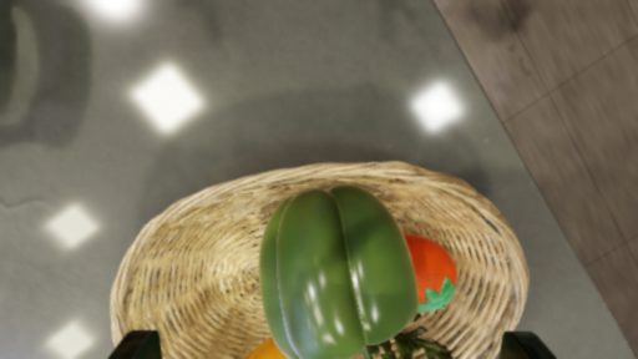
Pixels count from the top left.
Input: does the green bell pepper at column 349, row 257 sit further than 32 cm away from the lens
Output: no
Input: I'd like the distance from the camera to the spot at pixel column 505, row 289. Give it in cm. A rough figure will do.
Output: 22 cm
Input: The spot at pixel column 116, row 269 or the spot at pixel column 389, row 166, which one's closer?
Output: the spot at pixel column 389, row 166
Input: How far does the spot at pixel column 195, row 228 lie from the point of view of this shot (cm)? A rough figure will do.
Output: 22 cm
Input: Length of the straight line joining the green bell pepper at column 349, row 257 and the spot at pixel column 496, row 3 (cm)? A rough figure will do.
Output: 116 cm
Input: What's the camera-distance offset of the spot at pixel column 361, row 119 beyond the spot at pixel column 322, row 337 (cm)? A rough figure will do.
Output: 8 cm
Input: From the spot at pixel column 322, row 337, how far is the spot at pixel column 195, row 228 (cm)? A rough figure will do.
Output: 10 cm
